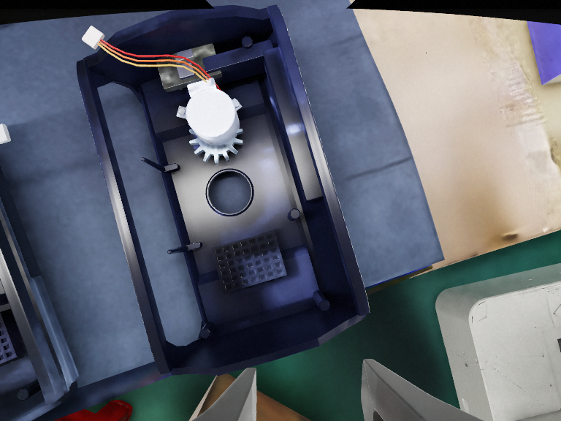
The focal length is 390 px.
nearer item, point (137, 69) vs point (537, 148):
point (137, 69)
lens-to-point (56, 88) distance:
0.273 m
distance camera to point (58, 267):
0.266 m
point (339, 345) depth (from camera):
1.112 m
